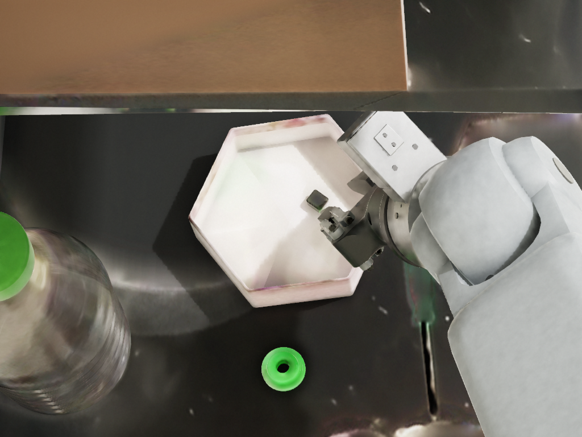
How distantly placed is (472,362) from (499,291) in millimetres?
43

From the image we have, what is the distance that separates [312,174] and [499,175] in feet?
1.286

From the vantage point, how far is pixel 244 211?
1445mm

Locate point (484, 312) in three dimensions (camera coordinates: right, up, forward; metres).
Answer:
(0.106, -0.051, 1.024)

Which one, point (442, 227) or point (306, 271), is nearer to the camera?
point (442, 227)

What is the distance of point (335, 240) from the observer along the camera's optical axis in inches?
50.63

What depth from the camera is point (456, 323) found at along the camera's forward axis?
1.040 m

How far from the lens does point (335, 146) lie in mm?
1456

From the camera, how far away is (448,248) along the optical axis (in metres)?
1.081

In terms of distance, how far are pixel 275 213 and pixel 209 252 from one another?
5.9cm

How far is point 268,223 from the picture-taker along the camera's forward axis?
144.1cm

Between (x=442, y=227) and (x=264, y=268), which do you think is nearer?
(x=442, y=227)

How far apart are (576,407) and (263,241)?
52.6cm

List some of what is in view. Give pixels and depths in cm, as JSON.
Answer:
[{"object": "green ring", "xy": [296, 361], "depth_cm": 139.6}]

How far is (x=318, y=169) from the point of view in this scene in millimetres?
1451

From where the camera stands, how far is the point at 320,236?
1.434m

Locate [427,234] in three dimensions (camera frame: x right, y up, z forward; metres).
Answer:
(0.080, -0.010, 1.100)
